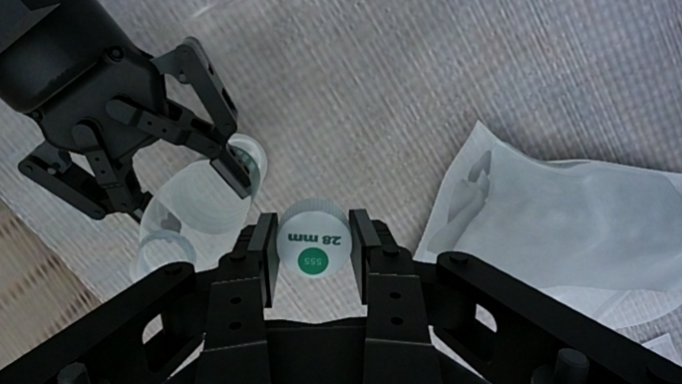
**Tell me: the surface at (645, 115) or the surface at (656, 354), which is nearer the camera? Answer in a sentence.**
In the comparison between the surface at (645, 115) and the surface at (656, 354), the closer to the camera is the surface at (656, 354).

**Could you estimate how far the surface at (521, 35) is from the camera? Answer in a sentence.**
Seen from the camera, the surface at (521, 35) lies at a depth of 370 mm.

**What is the depth value of the surface at (678, 334)? Answer in a sentence.**
In camera coordinates, the surface at (678, 334) has a depth of 503 mm.

**What distance is the surface at (378, 23) from the camera at? Answer in a sentence.**
The surface at (378, 23) sits 356 mm from the camera.

